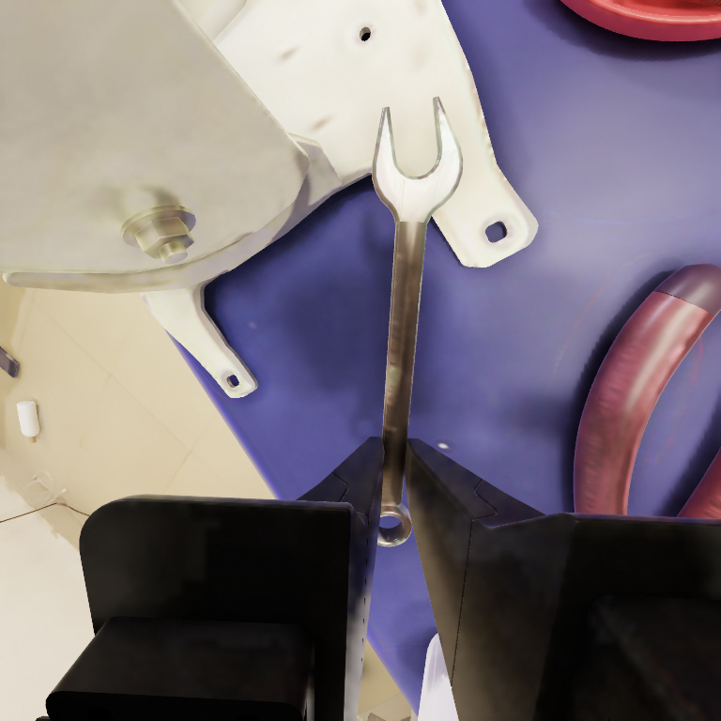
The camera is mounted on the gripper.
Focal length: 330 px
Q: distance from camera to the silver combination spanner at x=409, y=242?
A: 0.084 m
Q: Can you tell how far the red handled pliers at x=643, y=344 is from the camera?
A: 0.109 m
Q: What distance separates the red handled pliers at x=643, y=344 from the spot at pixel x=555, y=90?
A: 0.090 m
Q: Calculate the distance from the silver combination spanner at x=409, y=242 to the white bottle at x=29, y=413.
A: 1.828 m
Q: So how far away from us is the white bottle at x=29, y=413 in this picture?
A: 1.312 m
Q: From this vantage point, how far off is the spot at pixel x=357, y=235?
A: 0.141 m
